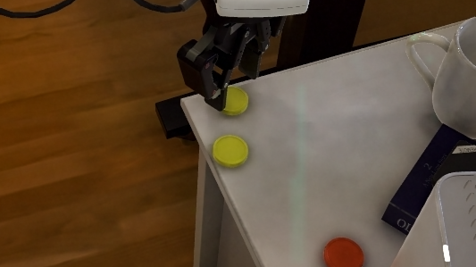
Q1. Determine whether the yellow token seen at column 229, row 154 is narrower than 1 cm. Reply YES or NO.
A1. NO.

